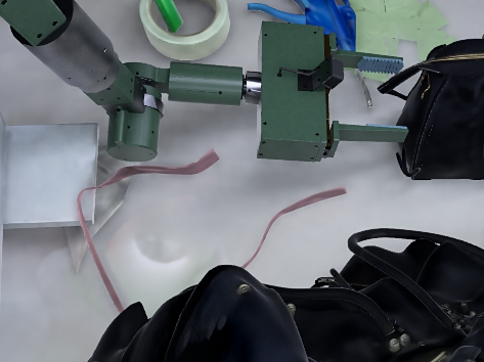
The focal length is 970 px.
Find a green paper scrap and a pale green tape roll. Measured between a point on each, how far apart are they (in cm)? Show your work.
Green paper scrap: at (396, 20), depth ≈ 127.0 cm
Pale green tape roll: at (194, 43), depth ≈ 116.9 cm
Gap across the image ≈ 25.6 cm
Depth gap = 127.0 - 116.9 = 10.1 cm
Total distance = √(gap across the image² + depth gap²) = √(25.6² + 10.1²) = 27.5 cm
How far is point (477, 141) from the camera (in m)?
1.11
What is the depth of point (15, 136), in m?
1.07
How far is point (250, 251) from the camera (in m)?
1.13
